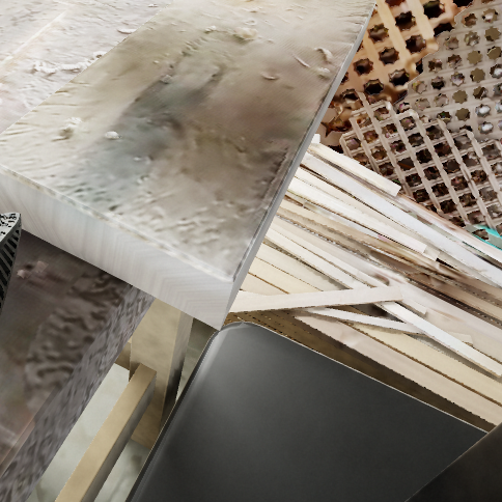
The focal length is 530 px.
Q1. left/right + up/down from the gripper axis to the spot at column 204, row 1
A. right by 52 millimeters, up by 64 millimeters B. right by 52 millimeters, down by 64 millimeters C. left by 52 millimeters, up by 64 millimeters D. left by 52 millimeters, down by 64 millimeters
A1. A

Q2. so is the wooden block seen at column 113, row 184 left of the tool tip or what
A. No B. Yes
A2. A

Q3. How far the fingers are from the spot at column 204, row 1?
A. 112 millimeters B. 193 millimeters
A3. B

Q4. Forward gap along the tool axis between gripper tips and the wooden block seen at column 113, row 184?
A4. 14 millimeters

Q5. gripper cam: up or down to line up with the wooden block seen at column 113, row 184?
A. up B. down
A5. B

